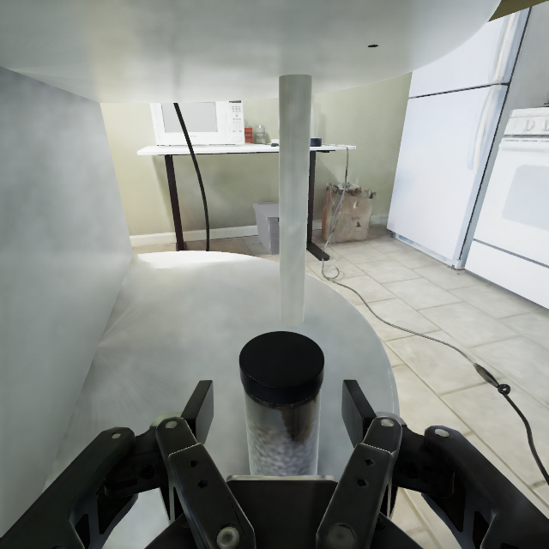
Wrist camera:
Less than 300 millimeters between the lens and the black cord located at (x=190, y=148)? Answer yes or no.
No

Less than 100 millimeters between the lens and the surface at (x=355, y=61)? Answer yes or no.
No

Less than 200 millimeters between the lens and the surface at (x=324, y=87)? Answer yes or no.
No

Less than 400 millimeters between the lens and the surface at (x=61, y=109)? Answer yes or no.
Yes

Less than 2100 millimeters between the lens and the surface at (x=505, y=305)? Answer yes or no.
Yes

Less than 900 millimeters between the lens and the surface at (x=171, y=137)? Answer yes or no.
No

